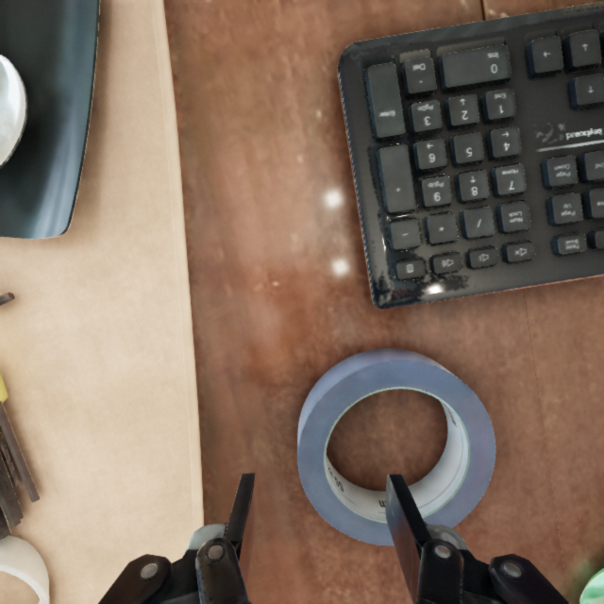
- depth reading for the point at (7, 554) (inches): 8.3
- depth reading for the blue tape roll at (358, 517) (inches): 8.0
- depth reading for the point at (389, 10) (inches): 7.6
- depth reading for the point at (60, 200) (inches): 6.7
- depth reading for the point at (319, 484) (inches): 7.8
